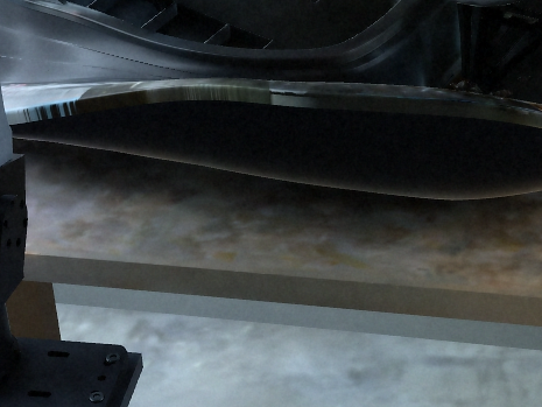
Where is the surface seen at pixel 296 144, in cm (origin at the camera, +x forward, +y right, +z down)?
(103.9, 1.8, -4.2)

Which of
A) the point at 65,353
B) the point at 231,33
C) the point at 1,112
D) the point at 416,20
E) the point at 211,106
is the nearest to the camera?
the point at 1,112

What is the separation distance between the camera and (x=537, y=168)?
3.361 ft

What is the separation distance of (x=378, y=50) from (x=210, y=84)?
5.23 inches

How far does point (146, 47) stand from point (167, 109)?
0.065 m

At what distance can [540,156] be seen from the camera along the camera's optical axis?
1.015 meters

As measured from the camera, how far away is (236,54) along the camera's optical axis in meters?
1.066

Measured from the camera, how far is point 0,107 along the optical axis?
0.892 m

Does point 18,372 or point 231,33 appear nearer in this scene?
point 18,372

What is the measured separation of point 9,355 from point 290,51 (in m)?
0.305

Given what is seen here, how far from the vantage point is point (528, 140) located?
100.3cm

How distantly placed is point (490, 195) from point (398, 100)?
0.122 meters

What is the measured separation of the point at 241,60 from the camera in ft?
3.491

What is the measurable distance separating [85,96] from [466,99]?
0.283 metres

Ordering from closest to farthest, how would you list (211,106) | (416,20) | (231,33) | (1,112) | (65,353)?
1. (1,112)
2. (65,353)
3. (211,106)
4. (416,20)
5. (231,33)

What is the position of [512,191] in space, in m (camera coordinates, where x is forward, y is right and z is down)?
(1.060, 0.173, -0.008)

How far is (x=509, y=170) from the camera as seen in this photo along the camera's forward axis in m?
1.024

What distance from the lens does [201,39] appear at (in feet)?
3.938

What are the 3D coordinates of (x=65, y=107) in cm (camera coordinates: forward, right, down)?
(109.1, -15.3, -7.1)

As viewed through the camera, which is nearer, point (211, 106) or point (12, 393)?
point (12, 393)

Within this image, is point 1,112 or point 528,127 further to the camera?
point 528,127

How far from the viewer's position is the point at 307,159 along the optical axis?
1.050 meters

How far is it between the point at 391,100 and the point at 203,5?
0.929ft
